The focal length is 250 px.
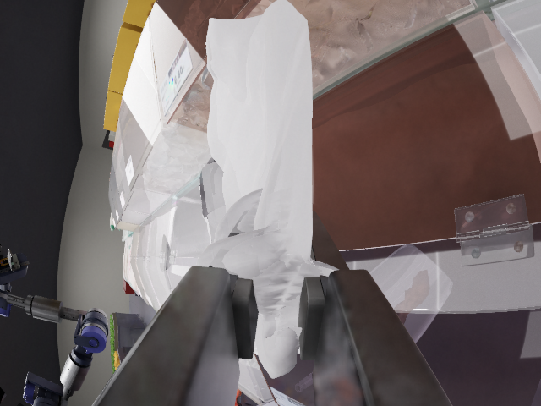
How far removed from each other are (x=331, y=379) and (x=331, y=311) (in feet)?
0.04

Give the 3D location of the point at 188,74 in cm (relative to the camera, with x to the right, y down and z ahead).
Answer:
(-8.1, -12.8, 21.9)

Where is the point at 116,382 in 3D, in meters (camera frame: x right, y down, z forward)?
(-0.015, 0.017, 0.016)

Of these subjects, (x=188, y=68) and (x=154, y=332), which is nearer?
(x=154, y=332)

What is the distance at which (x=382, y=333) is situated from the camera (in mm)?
24

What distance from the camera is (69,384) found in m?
0.44

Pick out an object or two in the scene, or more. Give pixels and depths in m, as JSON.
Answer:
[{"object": "translucent plastic bag", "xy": [243, 131], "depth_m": 0.171}]

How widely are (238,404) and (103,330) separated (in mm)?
573

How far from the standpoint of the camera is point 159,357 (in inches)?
0.81

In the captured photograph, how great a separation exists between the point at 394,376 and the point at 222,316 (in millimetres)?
25

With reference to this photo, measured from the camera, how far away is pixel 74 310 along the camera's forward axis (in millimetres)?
547

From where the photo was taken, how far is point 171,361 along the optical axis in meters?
0.02

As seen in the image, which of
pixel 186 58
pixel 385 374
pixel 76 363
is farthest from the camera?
pixel 76 363

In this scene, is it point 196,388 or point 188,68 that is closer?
point 196,388

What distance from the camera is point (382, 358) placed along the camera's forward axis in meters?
0.02

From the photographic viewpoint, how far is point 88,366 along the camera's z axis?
1.653ft

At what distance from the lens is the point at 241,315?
0.138 ft
